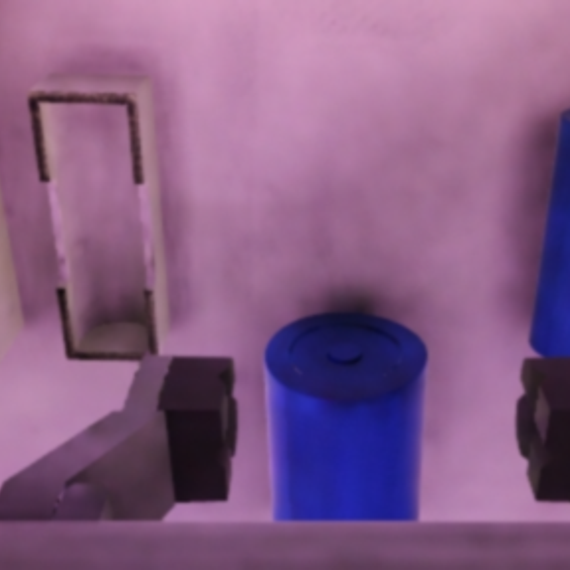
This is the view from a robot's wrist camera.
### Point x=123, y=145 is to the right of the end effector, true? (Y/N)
N

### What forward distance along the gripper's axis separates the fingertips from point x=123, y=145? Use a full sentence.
The along-axis distance from the fingertips to point x=123, y=145 works out to 3.5 centimetres.

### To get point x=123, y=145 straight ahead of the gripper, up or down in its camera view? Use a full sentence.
For the fingers to point right at point x=123, y=145, the wrist-cam view says move up.

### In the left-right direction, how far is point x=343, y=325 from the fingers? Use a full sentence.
I need to move sideways to line up with point x=343, y=325, and the move is 0.5 centimetres to the left.

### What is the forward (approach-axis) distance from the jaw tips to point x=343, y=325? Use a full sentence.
Along the gripper's pointing direction, point x=343, y=325 lies ahead of the fingertips by 3.1 centimetres.

